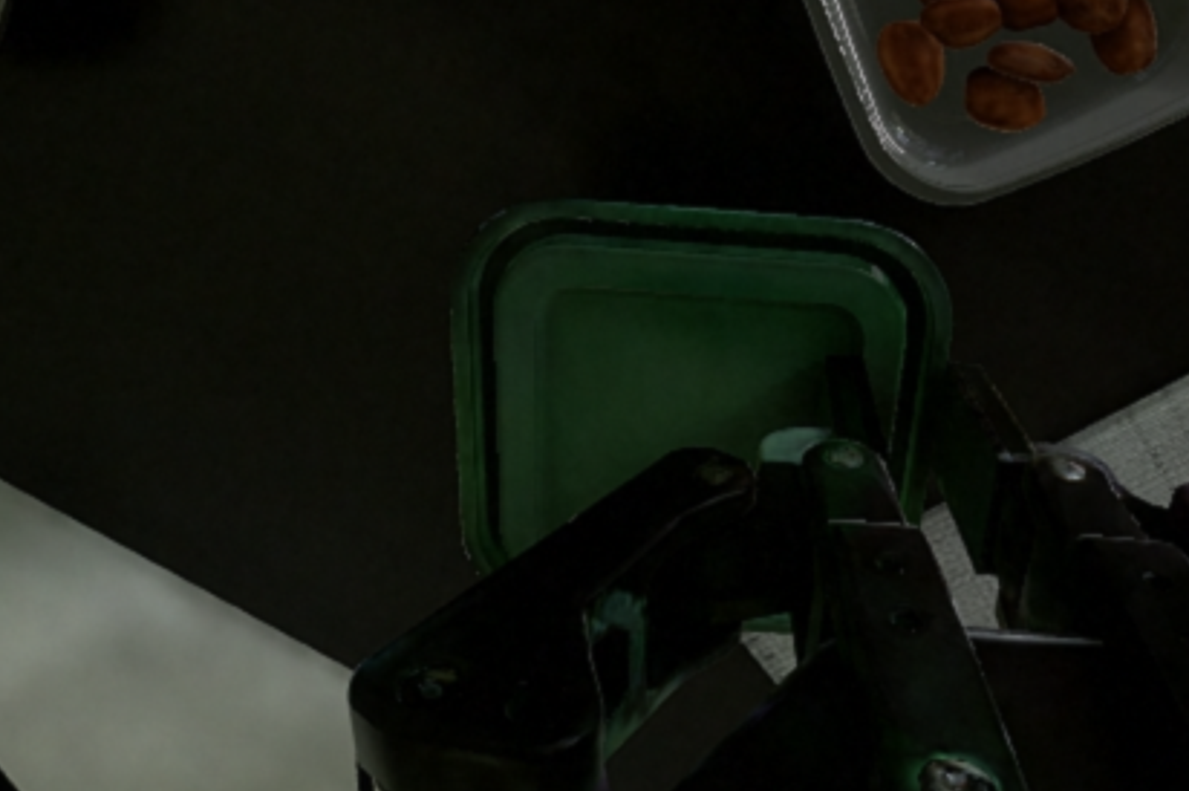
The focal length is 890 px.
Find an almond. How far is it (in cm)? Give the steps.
Location: (1002, 108)
Edges: (964, 89), (1044, 117)
Size in pixels = sqrt((1044 - 964)**2 + (117 - 89)**2) = 85 px
True size ~ 1.9 cm
Distance from the camera = focal length * true size / size in pixels = 890 * 1.9 / 85 = 19.9 cm
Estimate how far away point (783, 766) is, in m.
0.077
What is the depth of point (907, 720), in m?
0.075
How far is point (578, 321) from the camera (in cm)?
16.5
